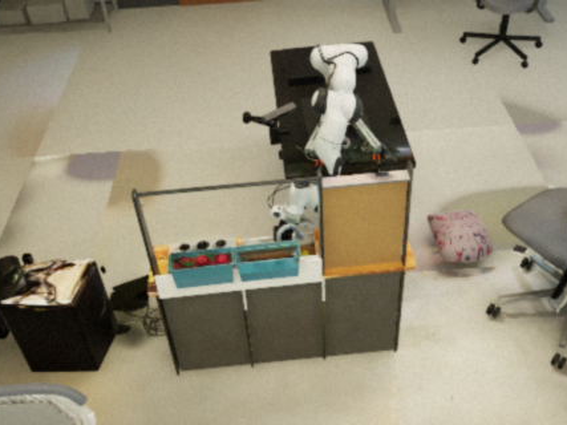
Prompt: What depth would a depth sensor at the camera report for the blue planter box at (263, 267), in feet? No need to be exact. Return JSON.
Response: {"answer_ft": 8}

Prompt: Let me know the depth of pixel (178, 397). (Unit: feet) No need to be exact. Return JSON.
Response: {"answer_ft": 10}

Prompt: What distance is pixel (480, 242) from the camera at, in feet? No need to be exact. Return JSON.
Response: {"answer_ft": 11}

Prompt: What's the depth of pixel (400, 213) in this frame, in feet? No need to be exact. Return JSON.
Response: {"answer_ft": 8}

